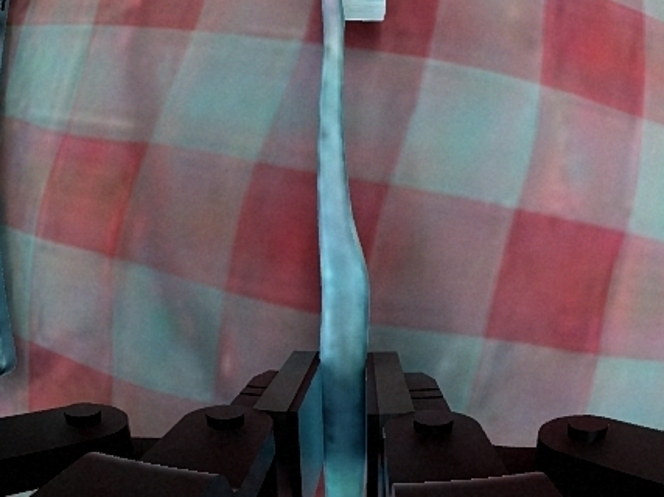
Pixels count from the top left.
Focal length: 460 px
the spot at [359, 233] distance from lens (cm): 10.2
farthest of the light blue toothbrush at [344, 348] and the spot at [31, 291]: spot at [31, 291]
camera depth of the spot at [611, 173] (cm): 9.6
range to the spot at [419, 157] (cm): 10.0
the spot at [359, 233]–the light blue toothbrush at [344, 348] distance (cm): 2.8
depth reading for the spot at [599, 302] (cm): 9.7
